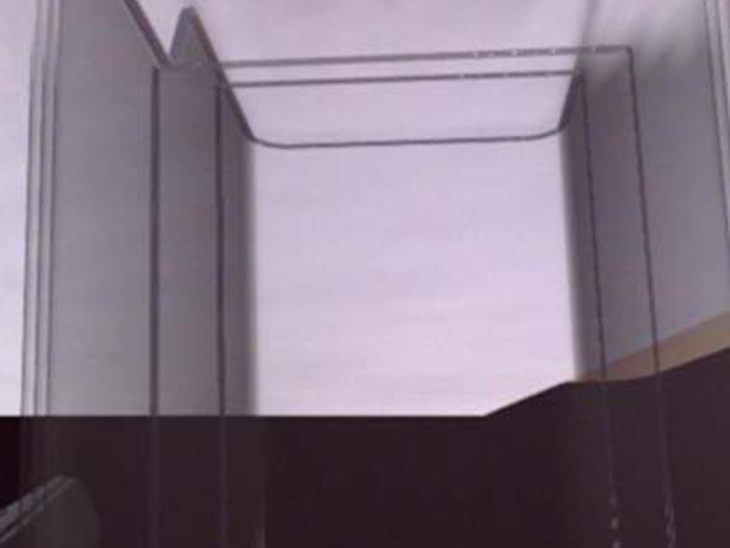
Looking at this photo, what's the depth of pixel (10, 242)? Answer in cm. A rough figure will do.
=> The camera is 30 cm from pixel (10, 242).
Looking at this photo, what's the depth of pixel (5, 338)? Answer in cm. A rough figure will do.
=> The camera is 42 cm from pixel (5, 338).
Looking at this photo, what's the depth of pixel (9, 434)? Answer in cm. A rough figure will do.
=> The camera is 135 cm from pixel (9, 434).
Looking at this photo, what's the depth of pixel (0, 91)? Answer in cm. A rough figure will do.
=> The camera is 20 cm from pixel (0, 91).
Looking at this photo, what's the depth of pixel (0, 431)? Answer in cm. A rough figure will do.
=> The camera is 135 cm from pixel (0, 431).
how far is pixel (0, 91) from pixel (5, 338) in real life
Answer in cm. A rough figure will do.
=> About 23 cm apart.
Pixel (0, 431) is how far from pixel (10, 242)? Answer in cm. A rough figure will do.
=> 111 cm
